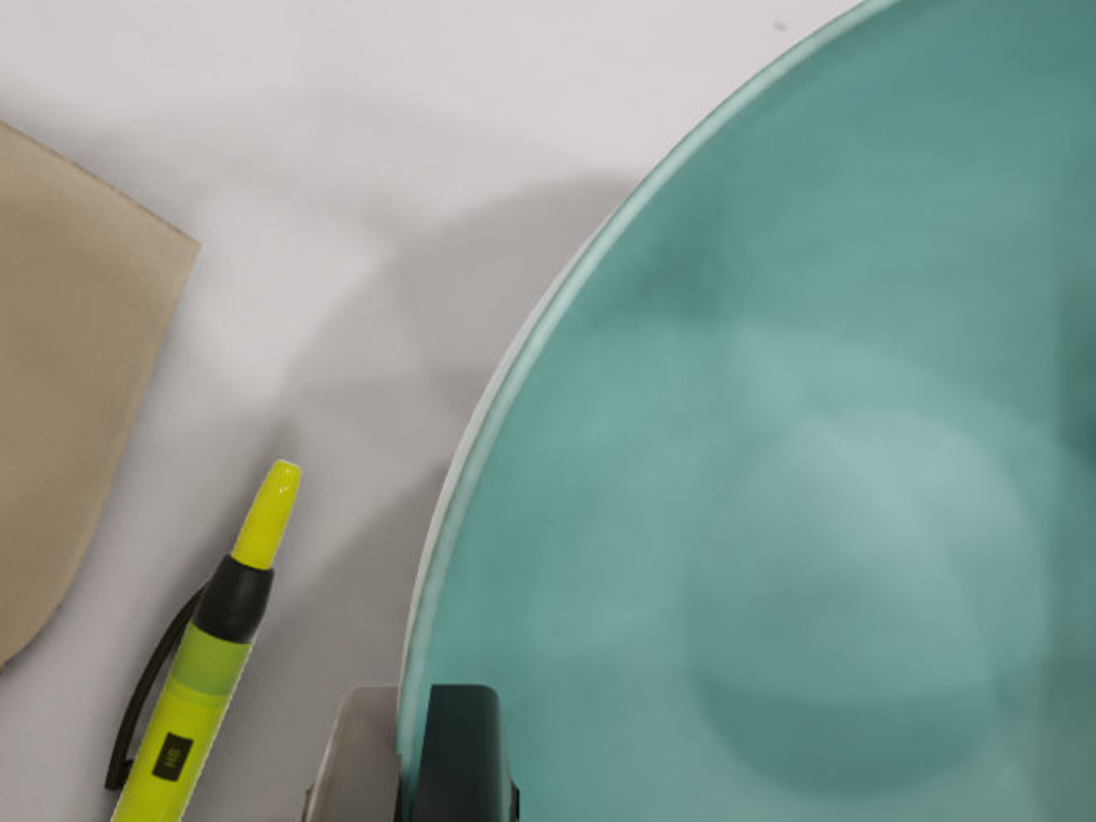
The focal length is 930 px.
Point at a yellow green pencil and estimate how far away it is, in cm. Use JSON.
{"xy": [178, 755], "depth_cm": 17.3}
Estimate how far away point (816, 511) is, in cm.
15.3
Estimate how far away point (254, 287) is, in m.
0.182
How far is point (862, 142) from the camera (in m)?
0.126
